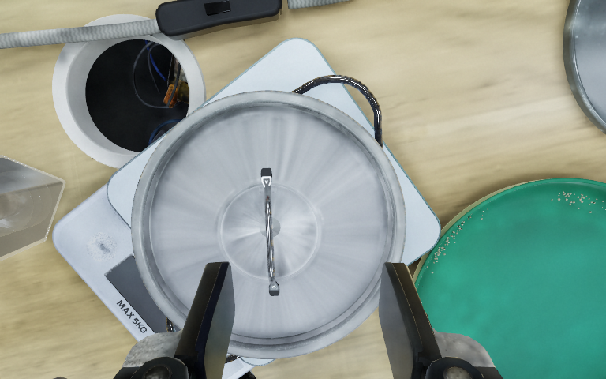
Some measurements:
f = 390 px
- Is the silver pot at x=342, y=80 more distant from the camera than 42 centimetres?
- no
- Find the distance between the spot at pixel x=372, y=139 and the camera.
- 16.6 centimetres
- Estimate depth: the spot at pixel x=39, y=42.
- 22.5 centimetres
- What's the 3D distance the silver pot at x=342, y=80 to the spot at pixel x=65, y=28?
- 18.0 centimetres
- Depth of the spot at pixel x=40, y=170 from the viewer?
- 25.0 centimetres
- Measure how far the spot at pixel x=285, y=60 and the spot at pixel x=39, y=42 are from each other.
- 14.3 centimetres
- The spot at pixel x=65, y=28 and the spot at pixel x=274, y=288: which one is nearer to the camera?
- the spot at pixel x=274, y=288
